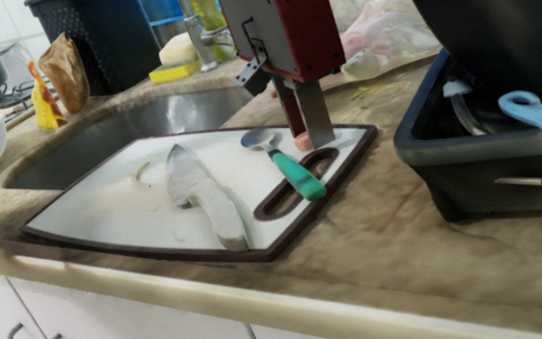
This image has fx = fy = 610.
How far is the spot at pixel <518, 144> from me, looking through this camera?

363 mm.

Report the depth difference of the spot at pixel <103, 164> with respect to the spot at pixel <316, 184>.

262 mm.

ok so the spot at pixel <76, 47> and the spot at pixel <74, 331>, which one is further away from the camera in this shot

The spot at pixel <76, 47>.

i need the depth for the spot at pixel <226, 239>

488 mm.

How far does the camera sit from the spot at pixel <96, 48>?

1091 mm.

